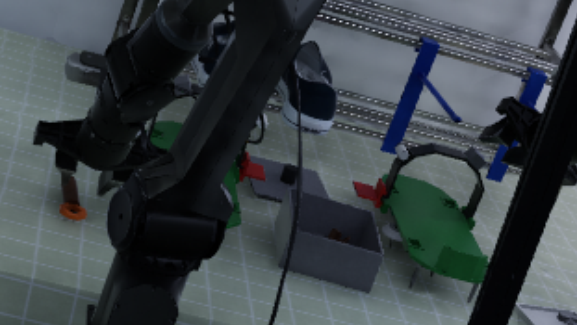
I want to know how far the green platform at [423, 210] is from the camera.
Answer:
1.71 m
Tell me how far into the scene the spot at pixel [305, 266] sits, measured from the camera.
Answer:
1.52 m
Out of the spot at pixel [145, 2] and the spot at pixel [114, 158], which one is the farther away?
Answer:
the spot at pixel [145, 2]
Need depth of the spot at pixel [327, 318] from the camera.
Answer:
1.45 m
